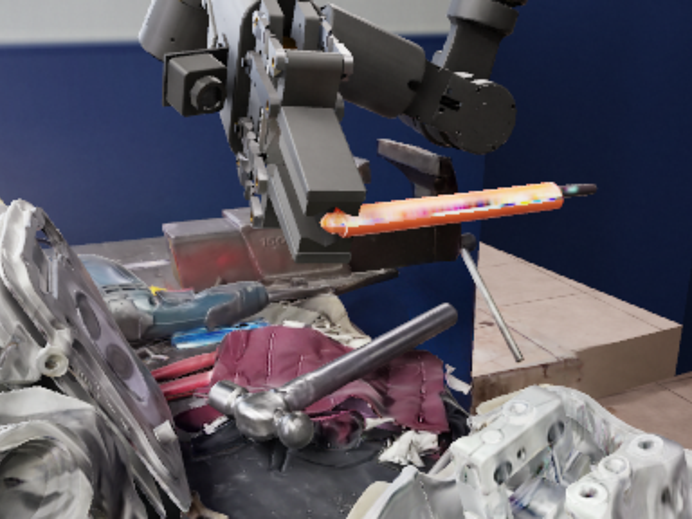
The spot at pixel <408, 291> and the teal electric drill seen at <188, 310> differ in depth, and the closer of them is the teal electric drill seen at <188, 310>.
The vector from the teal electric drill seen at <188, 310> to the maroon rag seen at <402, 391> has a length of 23 centimeters.
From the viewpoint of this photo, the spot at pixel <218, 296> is 72 centimeters away.
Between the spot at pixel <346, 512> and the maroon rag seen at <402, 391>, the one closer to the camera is the spot at pixel <346, 512>.
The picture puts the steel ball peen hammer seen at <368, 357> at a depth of 61 centimeters.
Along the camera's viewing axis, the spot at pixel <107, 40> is 164 centimeters out.
